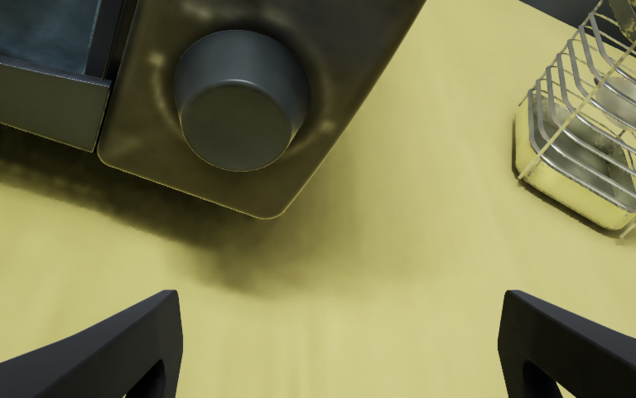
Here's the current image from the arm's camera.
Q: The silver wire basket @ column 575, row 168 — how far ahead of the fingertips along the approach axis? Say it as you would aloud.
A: Two hundred fifty-nine millimetres.
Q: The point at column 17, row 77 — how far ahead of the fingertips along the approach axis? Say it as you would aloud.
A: Sixty-three millimetres.
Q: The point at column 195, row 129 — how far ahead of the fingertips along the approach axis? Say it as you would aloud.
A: Forty-five millimetres.
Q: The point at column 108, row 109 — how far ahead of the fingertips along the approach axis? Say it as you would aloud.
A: Sixty-six millimetres.
